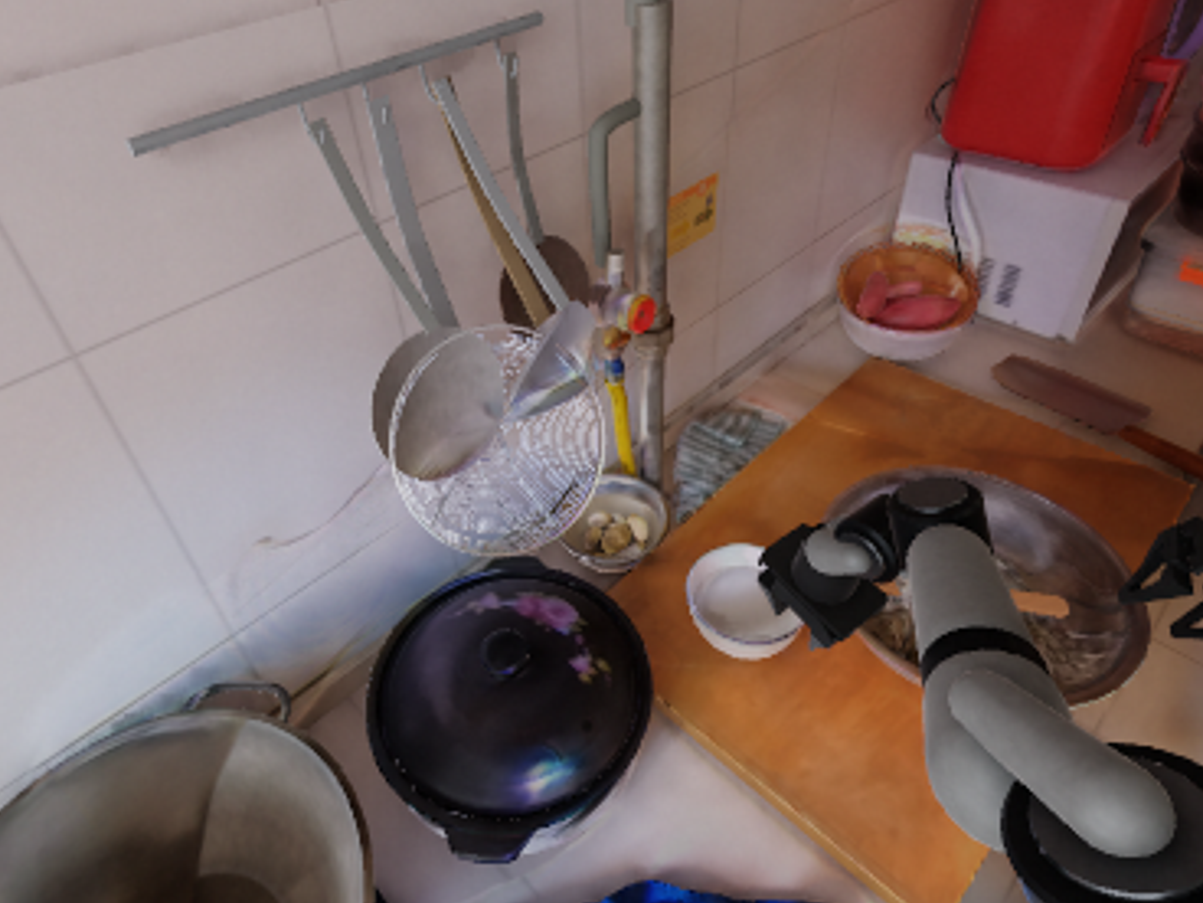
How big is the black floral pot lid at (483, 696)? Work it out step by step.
Real span ~ 24.9 cm
Opposite edges: (383, 696), (639, 696)
Apparent span = 639 - 383 = 256 px
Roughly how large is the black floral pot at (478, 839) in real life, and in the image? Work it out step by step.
Real span ~ 27.7 cm
Opposite edges: (411, 808), (617, 602)
Apparent span = sqrt((617 - 411)**2 + (808 - 602)**2) = 291 px
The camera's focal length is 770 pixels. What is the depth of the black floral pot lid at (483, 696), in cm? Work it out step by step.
Distance from the camera = focal length * real span / apparent span = 770 * 24.9 / 256 = 74.9 cm
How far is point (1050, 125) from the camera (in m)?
1.147
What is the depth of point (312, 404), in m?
0.690
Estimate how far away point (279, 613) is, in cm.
76.9
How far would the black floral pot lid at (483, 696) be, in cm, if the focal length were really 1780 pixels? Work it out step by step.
Distance from the camera = focal length * real span / apparent span = 1780 * 24.9 / 256 = 173.1 cm
